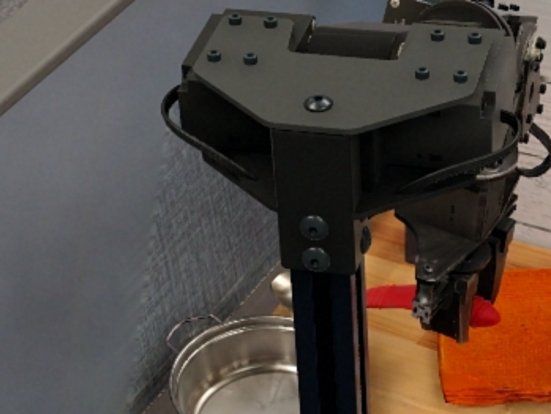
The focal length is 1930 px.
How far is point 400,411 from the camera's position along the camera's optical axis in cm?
105.4

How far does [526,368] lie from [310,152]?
1.635ft

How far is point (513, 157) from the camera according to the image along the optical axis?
0.920m

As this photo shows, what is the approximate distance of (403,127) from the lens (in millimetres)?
606

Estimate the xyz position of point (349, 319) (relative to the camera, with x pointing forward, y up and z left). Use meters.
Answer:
(0.623, -0.037, -0.024)

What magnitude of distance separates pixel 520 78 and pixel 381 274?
28.7cm

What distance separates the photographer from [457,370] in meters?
1.061

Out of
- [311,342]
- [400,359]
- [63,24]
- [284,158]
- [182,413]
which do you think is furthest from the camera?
[400,359]

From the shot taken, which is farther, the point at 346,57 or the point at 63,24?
the point at 63,24

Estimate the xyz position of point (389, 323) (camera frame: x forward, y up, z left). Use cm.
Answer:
(111.4, -6.7, -6.6)

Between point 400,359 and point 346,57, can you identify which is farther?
point 400,359

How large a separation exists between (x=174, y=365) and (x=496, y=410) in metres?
0.177

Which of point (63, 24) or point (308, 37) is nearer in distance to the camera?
point (308, 37)

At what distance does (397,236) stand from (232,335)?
152 mm

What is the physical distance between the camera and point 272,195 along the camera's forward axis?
0.608 metres

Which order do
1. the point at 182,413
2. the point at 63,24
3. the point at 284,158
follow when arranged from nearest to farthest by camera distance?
the point at 284,158
the point at 63,24
the point at 182,413

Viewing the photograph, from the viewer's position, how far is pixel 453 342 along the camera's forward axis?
42.53 inches

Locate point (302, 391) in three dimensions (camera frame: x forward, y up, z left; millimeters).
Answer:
(646, -62, -9)

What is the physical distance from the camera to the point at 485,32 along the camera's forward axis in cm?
62.7

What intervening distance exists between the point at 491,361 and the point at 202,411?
16.2cm

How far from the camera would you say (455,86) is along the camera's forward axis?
1.955 feet

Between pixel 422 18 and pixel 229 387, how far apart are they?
340 millimetres

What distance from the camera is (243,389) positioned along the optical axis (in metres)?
1.077
